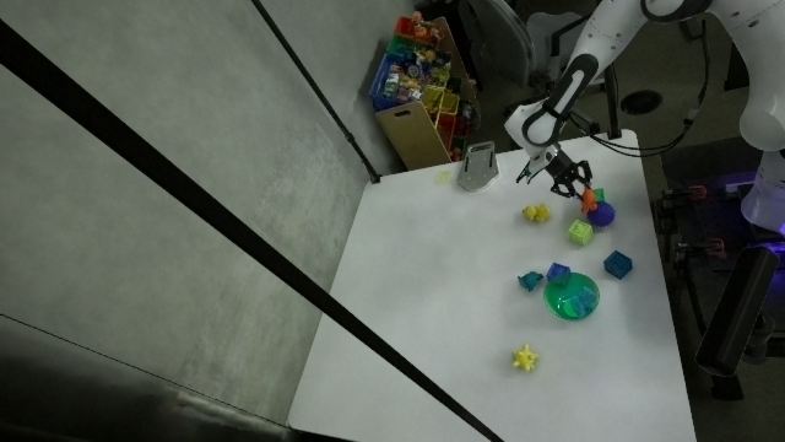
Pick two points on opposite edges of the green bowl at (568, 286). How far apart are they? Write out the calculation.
True size ~ 15.5 cm
Opposite edges: (553, 277), (591, 315)
Apparent size = sqrt((591 - 553)**2 + (315 - 277)**2) = 54 px
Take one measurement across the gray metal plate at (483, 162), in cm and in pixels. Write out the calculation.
True size ~ 16.6 cm
Opposite edges: (460, 171), (497, 164)
Apparent size = sqrt((497 - 460)**2 + (171 - 164)**2) = 38 px
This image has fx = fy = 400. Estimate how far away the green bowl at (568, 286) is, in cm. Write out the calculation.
Distance = focal length * true size / apparent size = 400 * 15.5 / 54 = 114.8 cm
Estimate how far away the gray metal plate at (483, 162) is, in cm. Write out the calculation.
Distance = focal length * true size / apparent size = 400 * 16.6 / 38 = 174.7 cm
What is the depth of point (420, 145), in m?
2.288
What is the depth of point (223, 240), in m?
1.299
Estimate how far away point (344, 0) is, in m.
2.318
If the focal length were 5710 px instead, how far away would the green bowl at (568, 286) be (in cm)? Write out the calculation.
Distance = focal length * true size / apparent size = 5710 * 15.5 / 54 = 1639.0 cm
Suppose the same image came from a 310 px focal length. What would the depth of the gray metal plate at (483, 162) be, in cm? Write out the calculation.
Distance = focal length * true size / apparent size = 310 * 16.6 / 38 = 135.4 cm
